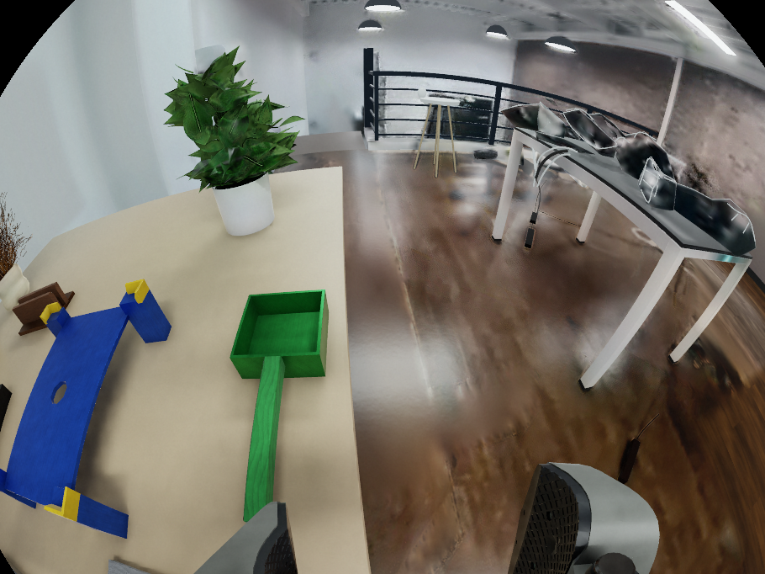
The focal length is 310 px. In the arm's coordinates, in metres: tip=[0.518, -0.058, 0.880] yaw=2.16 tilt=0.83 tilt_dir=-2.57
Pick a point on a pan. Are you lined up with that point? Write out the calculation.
Pan: pixel (287, 324)
Going straight down, the gripper lands at: (387, 553)
Error right in the picture ≈ -0.112 m
Error up in the picture ≈ 0.202 m
Picture right, in the arm's axes = (cos(yaw), sin(yaw)) = (cos(2.16), sin(2.16)) = (-0.556, 0.831)
Picture up, in the arm's axes = (-sin(yaw), cos(yaw)) = (-0.831, -0.556)
Move = error right * picture right + error up * picture up = -0.112 * (-0.556, 0.831) + 0.202 * (-0.831, -0.556) = (-0.106, -0.205) m
Target = tip + move = (0.518, -0.058) + (-0.106, -0.205) = (0.412, -0.263) m
Length of the move = sqrt((-0.106)^2 + (-0.205)^2) = 0.231 m
Lined up (within 0.02 m)? 0.231 >= 0.02, so no
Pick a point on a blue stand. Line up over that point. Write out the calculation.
Blue stand: pixel (59, 441)
Going straight down, the gripper lands at: (387, 553)
Error right in the picture ≈ -0.307 m
Error up in the picture ≈ 0.010 m
Picture right, in the arm's axes = (cos(yaw), sin(yaw)) = (cos(2.16), sin(2.16)) = (-0.556, 0.831)
Picture up, in the arm's axes = (-sin(yaw), cos(yaw)) = (-0.831, -0.556)
Move = error right * picture right + error up * picture up = -0.307 * (-0.556, 0.831) + 0.010 * (-0.831, -0.556) = (0.162, -0.261) m
Target = tip + move = (0.518, -0.058) + (0.162, -0.261) = (0.680, -0.319) m
Length of the move = sqrt(0.162^2 + (-0.261)^2) = 0.307 m
Already lined up (within 0.02 m)? 0.307 >= 0.02, so no
